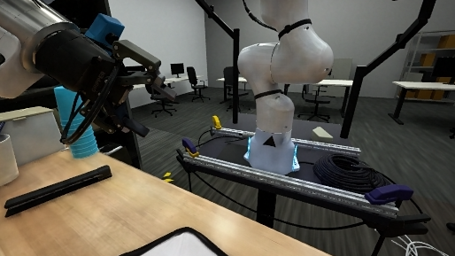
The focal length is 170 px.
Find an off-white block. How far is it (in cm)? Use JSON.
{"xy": [324, 135], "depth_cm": 69.0}
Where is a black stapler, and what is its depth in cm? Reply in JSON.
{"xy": [34, 196], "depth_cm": 38.0}
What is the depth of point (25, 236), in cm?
31.8
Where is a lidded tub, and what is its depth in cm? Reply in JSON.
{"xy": [27, 135], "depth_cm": 53.4}
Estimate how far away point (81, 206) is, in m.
0.38
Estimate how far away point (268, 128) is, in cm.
49.3
